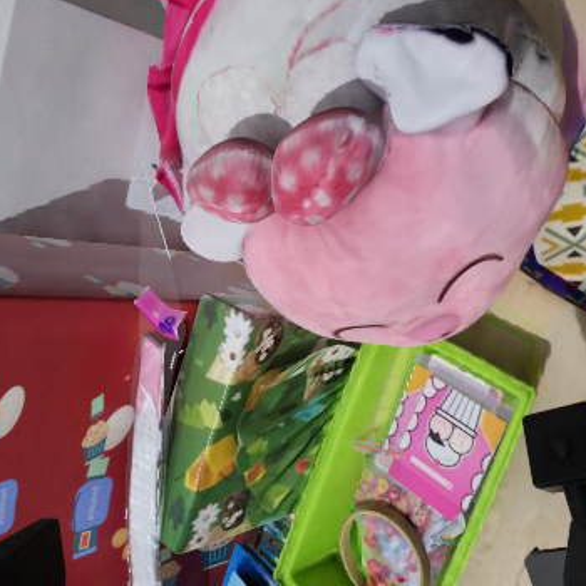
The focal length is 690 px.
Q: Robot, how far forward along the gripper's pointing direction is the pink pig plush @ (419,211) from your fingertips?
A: 29.6 centimeters
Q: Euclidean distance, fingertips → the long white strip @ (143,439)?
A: 42.2 centimeters
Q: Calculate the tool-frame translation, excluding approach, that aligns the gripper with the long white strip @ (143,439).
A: 12.4 centimeters to the left, 19.6 centimeters down
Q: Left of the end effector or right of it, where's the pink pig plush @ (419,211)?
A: Right
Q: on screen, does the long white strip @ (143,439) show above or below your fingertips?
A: Above
